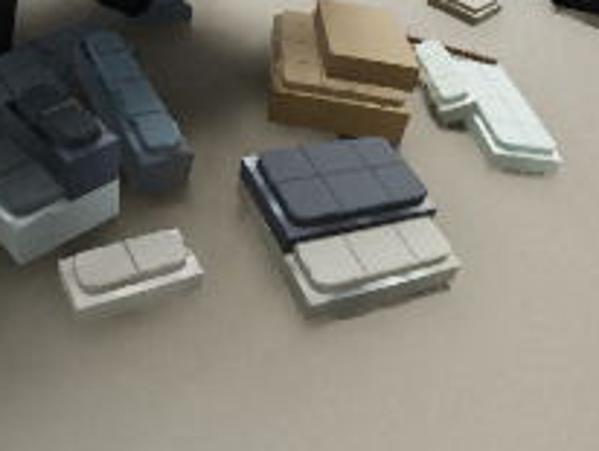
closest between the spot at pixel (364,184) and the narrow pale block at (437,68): the spot at pixel (364,184)
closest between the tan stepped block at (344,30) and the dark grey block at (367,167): the dark grey block
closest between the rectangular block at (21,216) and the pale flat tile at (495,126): the rectangular block
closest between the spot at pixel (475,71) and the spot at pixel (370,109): the spot at pixel (370,109)
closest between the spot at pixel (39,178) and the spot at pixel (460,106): the spot at pixel (39,178)
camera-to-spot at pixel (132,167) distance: 3 inches
